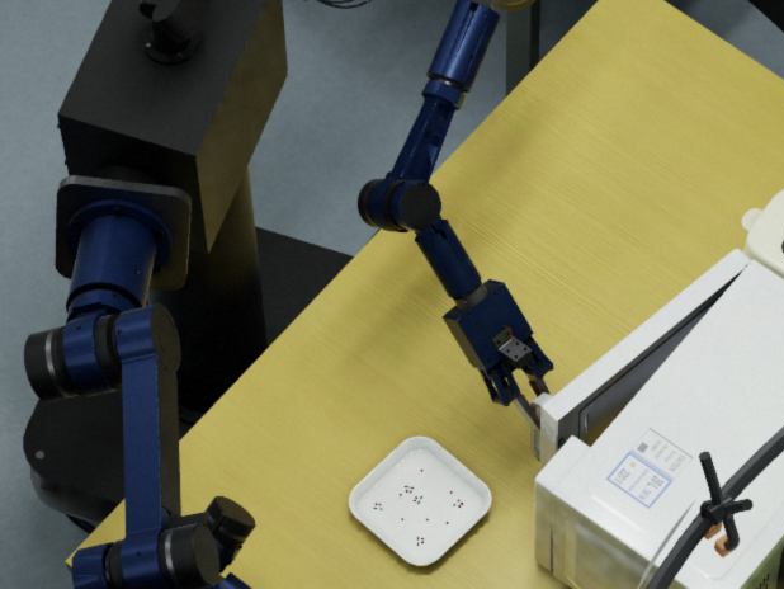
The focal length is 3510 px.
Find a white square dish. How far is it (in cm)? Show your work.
Location: (396, 507)
Edges: (381, 539), (459, 461)
Size in pixels = sqrt((459 - 381)**2 + (539 - 461)**2) = 110 px
Real size ~ 14.8 cm
Distance = focal length * real size / size in pixels = 3510 * 14.8 / 110 = 472.3 cm
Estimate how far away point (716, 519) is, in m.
3.119
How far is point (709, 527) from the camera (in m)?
3.171
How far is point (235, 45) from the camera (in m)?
4.322
